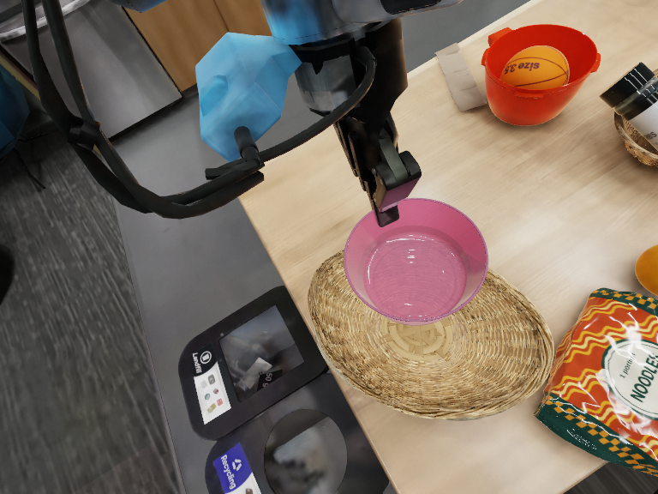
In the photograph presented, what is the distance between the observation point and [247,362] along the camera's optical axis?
124.5cm

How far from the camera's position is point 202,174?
2.123 metres

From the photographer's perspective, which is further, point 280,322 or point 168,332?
point 168,332

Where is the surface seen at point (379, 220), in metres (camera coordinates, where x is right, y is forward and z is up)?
(0.047, 0.338, 0.025)

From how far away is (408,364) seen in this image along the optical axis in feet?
1.298

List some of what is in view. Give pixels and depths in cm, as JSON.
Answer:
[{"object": "red bowl", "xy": [511, 103], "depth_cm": 50.6}, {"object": "basket", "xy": [416, 342], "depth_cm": 40.2}, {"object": "pink bowl", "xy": [431, 275], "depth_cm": 34.0}, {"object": "cardboard strip", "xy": [456, 83], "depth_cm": 61.8}]

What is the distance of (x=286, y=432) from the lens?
108.7 cm

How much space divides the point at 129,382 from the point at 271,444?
2.836 feet

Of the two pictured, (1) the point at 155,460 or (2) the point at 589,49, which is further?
(1) the point at 155,460

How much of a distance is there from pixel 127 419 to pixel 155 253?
0.801 meters

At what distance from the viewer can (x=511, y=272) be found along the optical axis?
1.468 ft

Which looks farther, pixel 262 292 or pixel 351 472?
pixel 262 292

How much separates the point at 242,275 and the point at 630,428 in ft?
5.128

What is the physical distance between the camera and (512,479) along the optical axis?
13.88 inches

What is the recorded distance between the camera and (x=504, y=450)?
1.197 ft

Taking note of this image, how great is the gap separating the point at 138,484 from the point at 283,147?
170.2 centimetres

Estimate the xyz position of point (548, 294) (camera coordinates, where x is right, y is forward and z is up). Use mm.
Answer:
(257, 425, -56)

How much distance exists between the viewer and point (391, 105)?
238mm
